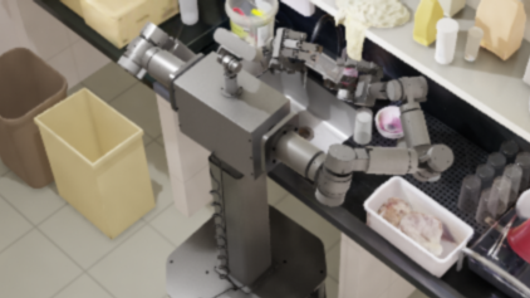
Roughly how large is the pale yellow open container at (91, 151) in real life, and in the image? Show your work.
Physical size ≈ 59.9 cm
Opposite edges: (64, 100), (136, 221)
Size in the image = √((136 − 64)² + (221 − 100)²) = 141 px
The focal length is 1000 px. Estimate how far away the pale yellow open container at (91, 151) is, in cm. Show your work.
Depth = focal length × physical size ÷ size in the image = 1000 × 59.9 ÷ 141 = 424.8 cm
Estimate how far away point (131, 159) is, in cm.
404.6
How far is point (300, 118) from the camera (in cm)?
372.4
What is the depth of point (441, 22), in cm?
284.0
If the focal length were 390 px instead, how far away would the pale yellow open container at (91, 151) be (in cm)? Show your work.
Depth = focal length × physical size ÷ size in the image = 390 × 59.9 ÷ 141 = 165.7 cm
